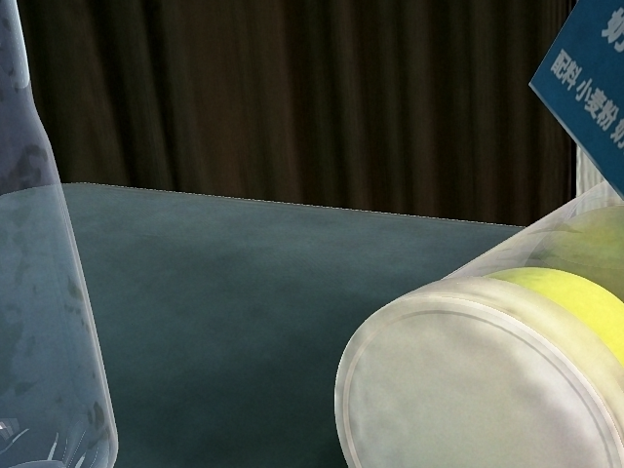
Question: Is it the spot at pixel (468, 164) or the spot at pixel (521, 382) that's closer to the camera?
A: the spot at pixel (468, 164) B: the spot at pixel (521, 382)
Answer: B: the spot at pixel (521, 382)

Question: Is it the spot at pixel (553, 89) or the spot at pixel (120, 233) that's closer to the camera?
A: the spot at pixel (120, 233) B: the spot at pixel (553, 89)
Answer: B: the spot at pixel (553, 89)

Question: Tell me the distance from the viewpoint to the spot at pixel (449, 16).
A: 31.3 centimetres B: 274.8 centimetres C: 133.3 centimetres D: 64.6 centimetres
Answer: D: 64.6 centimetres

